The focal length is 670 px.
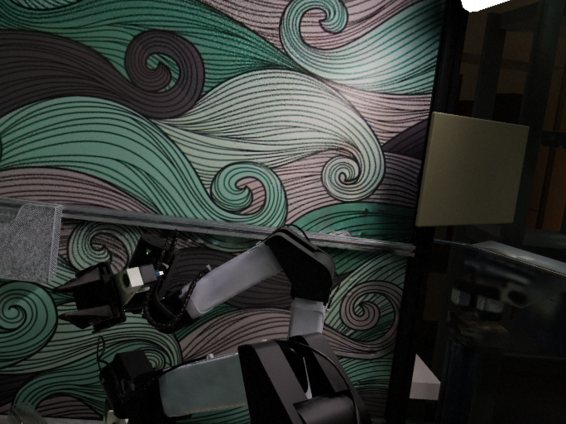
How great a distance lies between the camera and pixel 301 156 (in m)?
1.390

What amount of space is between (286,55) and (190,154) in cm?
27.6

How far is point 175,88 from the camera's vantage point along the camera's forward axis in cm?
134.1

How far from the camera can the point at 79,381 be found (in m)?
1.406

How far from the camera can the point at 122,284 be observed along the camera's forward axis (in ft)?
3.338

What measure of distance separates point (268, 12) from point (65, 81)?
0.419m

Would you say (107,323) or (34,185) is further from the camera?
(34,185)

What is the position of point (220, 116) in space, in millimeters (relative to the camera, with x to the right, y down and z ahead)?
(-126, -192, 1359)

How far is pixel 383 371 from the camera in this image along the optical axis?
148.1 cm

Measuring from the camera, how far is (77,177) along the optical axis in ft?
4.408

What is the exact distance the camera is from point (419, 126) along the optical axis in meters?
1.408

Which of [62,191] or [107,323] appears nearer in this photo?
[107,323]

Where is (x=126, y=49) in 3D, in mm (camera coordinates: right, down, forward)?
(-306, -318, 1319)

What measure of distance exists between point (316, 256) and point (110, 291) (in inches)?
12.94

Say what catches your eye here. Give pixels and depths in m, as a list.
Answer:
- translucent container (18,420): 1.222 m

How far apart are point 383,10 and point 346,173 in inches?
13.27

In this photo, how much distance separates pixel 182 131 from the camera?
135.4 centimetres
